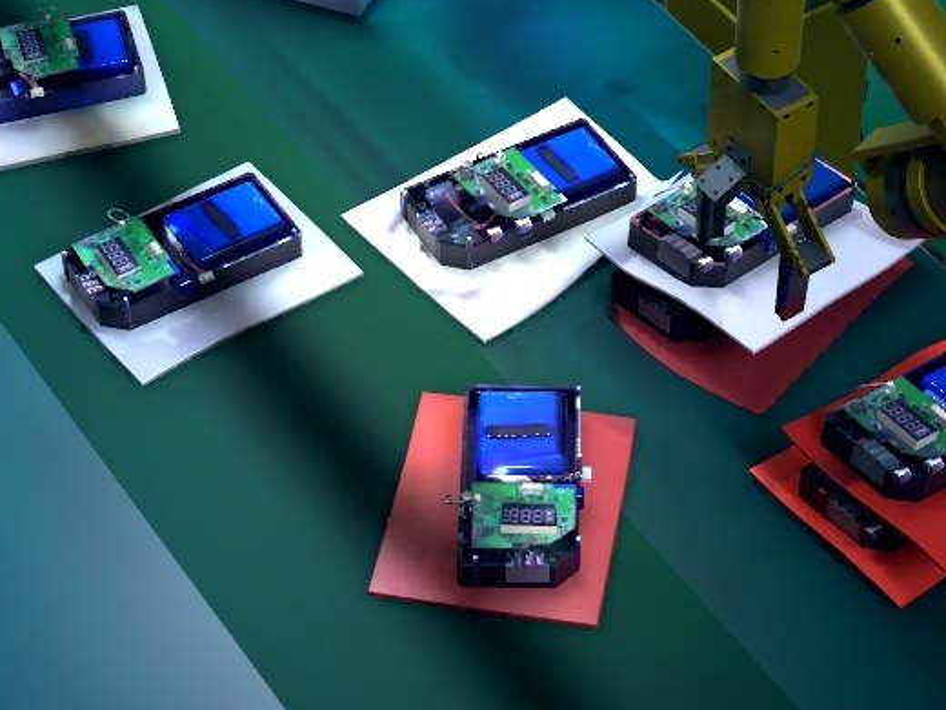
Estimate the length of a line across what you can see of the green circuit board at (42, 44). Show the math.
True size ≈ 6.9 cm
Edge pixels: (6, 58), (72, 34)
Size in pixels = sqrt((72 - 6)^2 + (58 - 34)^2) = 70 px
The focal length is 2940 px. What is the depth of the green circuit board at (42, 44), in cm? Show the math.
Depth = focal length * true size / size in pixels = 2940 * 6.9 / 70 = 289.8 cm
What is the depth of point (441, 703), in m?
2.333
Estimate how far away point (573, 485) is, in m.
2.424
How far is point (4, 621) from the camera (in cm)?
241.1
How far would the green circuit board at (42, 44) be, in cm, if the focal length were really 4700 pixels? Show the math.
Depth = focal length * true size / size in pixels = 4700 * 6.9 / 70 = 463.3 cm
